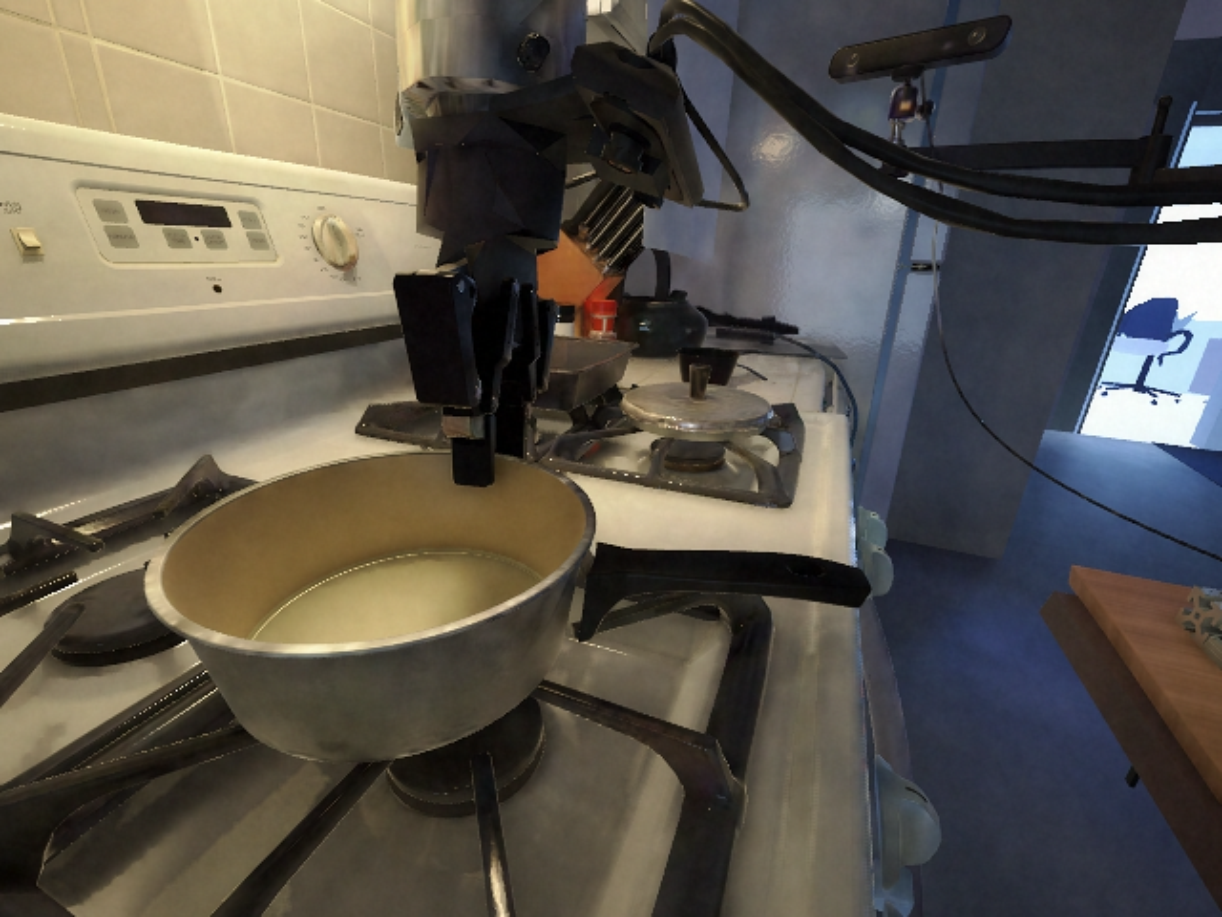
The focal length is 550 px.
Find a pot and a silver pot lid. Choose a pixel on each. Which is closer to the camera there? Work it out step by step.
Pot: at (333, 597), depth ≈ 26.7 cm
Silver pot lid: at (667, 404), depth ≈ 54.4 cm
Depths: 26.7 < 54.4
Closer to the camera: pot
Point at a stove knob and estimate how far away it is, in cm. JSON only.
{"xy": [904, 816], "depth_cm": 25.6}
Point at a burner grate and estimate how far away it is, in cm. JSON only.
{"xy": [776, 490], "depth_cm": 44.8}
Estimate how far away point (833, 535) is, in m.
0.386
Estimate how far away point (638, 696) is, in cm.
29.0
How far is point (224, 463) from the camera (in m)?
0.496
